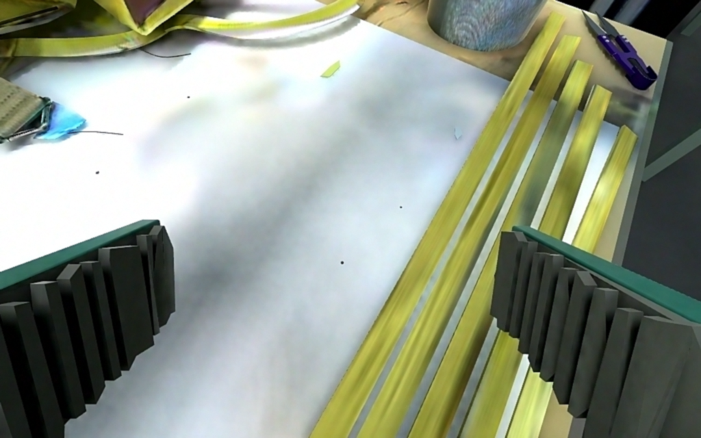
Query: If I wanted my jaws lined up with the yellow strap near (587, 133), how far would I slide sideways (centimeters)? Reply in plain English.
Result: 17.8 centimetres right, roughly.
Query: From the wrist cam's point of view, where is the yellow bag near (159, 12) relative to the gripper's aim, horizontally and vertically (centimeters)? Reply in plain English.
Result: Go 12.8 centimetres left and 11.7 centimetres up.
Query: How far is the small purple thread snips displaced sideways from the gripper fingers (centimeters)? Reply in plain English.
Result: 24.4 centimetres right, more or less.
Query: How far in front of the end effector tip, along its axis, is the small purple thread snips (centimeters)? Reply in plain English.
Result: Something like 20.5 centimetres.
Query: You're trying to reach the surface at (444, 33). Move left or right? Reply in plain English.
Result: My answer: right.
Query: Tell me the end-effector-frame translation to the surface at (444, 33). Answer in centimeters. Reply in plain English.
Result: Move 9.1 centimetres right, 12.2 centimetres up and 24.1 centimetres forward.
